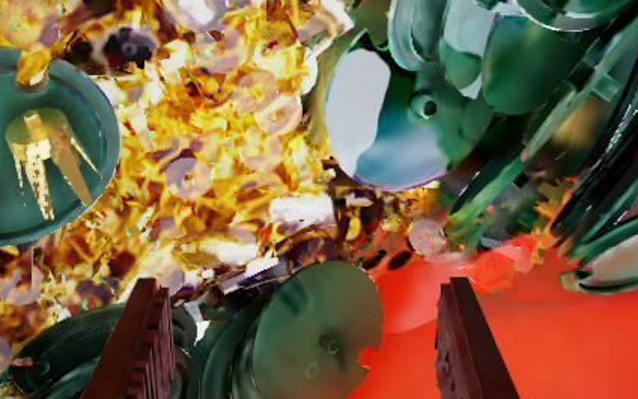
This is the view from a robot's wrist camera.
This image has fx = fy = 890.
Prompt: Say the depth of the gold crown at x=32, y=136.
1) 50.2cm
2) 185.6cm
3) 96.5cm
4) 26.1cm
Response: 4)

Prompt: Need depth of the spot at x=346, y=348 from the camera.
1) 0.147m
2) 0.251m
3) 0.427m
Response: 3)

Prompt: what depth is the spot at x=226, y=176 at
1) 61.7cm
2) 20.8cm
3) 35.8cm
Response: 3)

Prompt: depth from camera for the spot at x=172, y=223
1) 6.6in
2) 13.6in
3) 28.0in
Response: 2)

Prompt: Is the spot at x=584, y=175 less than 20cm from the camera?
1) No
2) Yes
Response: 1)

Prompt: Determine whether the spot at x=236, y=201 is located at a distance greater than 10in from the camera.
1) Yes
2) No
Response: 1)

